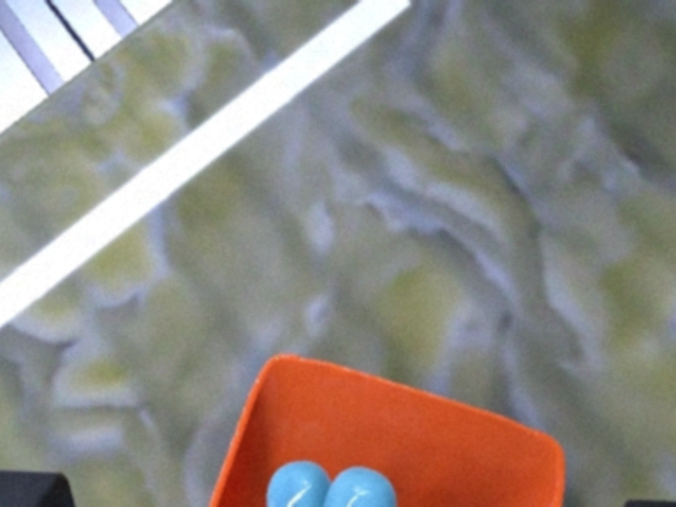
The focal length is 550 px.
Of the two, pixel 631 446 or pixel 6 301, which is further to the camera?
pixel 6 301

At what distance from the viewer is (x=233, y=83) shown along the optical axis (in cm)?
22.4

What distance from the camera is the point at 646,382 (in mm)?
189

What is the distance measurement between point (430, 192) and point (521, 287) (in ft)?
0.159

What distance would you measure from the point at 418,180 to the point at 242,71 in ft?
0.282

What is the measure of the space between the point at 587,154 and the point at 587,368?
7.9 cm

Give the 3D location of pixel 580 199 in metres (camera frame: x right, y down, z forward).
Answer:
(0.089, -0.020, 0.203)

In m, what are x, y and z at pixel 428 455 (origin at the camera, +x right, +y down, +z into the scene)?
(0.027, 0.060, 0.162)

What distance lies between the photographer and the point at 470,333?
0.197 meters

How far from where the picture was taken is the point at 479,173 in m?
0.208

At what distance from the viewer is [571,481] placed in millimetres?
186

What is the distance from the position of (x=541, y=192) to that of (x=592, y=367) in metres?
0.065

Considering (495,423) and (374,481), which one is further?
(495,423)

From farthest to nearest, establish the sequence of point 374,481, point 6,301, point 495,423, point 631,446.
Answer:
1. point 6,301
2. point 631,446
3. point 495,423
4. point 374,481

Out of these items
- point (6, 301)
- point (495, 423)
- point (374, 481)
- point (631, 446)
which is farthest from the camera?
point (6, 301)

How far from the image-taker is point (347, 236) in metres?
0.208

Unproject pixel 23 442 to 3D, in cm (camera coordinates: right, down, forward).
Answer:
(-11.9, 7.2, 20.4)

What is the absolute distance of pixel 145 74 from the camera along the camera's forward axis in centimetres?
22.8

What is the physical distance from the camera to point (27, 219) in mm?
221

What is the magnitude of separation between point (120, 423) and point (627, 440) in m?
0.180

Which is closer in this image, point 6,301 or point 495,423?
point 495,423

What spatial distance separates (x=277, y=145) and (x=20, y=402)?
141mm

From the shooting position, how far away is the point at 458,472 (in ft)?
0.530
